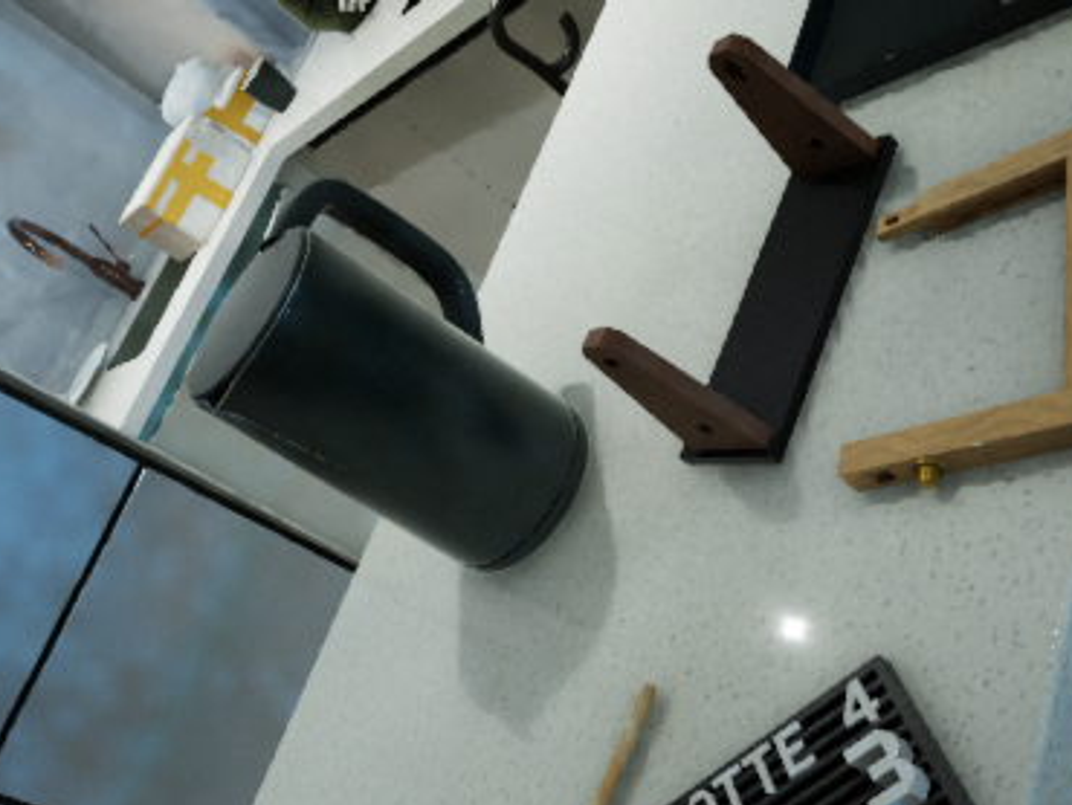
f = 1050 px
End to end, the box seen at column 166, row 212 spans about 10.5 in.
In camera coordinates, the box seen at column 166, row 212 has a depth of 82.0 in.
The estimated depth of the black electric kettle seen at column 343, row 418 from the camera is 24.6 in.
In reality, the black electric kettle seen at column 343, row 418 is 9.6 in wide.
The box seen at column 166, row 212 has a width of 6.8 in.
